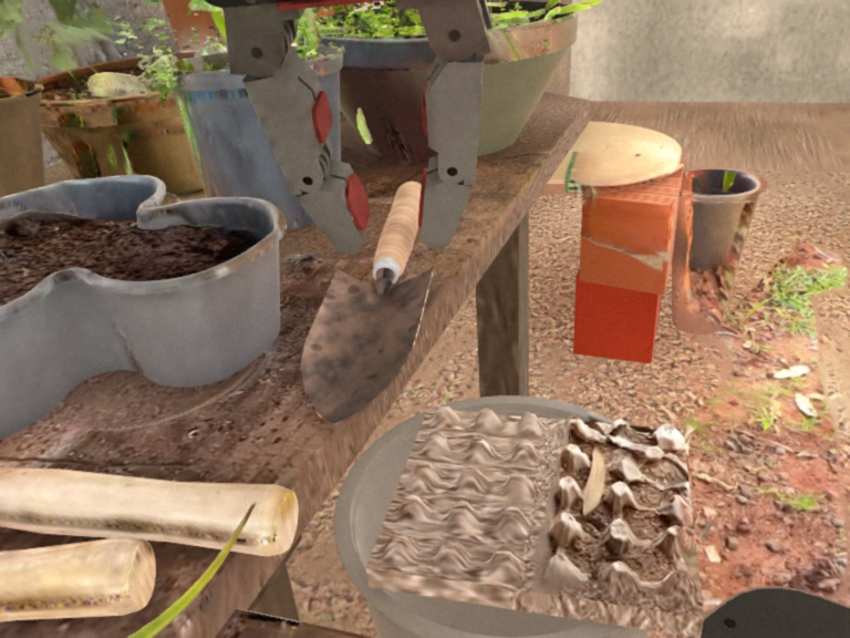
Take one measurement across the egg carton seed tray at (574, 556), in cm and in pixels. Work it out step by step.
Physical size: about 27.1 cm
Opposite edges: (397, 486), (694, 532)
Size in pixels = sqrt((694 - 397)^2 + (532 - 486)^2) = 301 px
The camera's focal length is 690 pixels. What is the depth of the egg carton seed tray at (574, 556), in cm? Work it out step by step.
Distance = focal length * physical size / size in pixels = 690 * 27.1 / 301 = 62.1 cm
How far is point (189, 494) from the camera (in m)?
0.241
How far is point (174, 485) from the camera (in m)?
0.246
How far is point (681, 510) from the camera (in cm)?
61.4
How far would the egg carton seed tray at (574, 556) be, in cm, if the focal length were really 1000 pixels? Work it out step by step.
Distance = focal length * physical size / size in pixels = 1000 * 27.1 / 301 = 90.0 cm
